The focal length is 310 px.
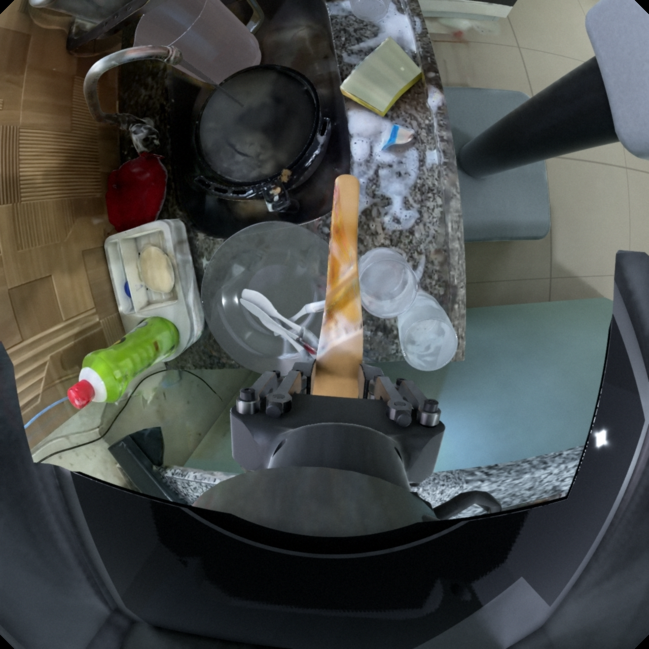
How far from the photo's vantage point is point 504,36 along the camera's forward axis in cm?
80.6

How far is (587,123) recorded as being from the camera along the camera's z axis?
25.7cm

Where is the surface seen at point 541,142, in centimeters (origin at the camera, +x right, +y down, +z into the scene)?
(39.9, -33.3, 39.9)

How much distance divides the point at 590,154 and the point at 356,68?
144.5cm

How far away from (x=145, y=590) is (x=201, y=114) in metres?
0.611

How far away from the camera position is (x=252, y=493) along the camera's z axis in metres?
0.045

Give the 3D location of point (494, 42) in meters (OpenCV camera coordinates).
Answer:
(0.776, -1.287, 0.833)

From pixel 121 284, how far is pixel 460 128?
1062mm

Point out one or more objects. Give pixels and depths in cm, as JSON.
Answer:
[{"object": "sponge", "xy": [388, 78], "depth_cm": 31.9}, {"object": "green detergent bottle", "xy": [138, 345], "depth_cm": 36.9}, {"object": "orange utensil", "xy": [341, 350], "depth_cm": 21.9}, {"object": "tap", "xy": [144, 139], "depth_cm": 34.5}, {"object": "translucent cup", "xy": [429, 335], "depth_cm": 41.5}, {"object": "round black container", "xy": [283, 105], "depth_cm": 42.5}]

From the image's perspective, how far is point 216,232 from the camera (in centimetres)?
50.4

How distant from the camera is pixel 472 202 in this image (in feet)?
2.964

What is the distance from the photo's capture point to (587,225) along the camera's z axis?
1047 mm

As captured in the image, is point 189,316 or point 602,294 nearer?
point 189,316

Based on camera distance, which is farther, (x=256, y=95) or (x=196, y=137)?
(x=196, y=137)

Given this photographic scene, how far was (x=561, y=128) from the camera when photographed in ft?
1.051

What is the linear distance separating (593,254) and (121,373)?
1.788 meters

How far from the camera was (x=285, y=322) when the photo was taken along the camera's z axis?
1.489 ft

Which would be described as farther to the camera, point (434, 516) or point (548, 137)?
point (548, 137)
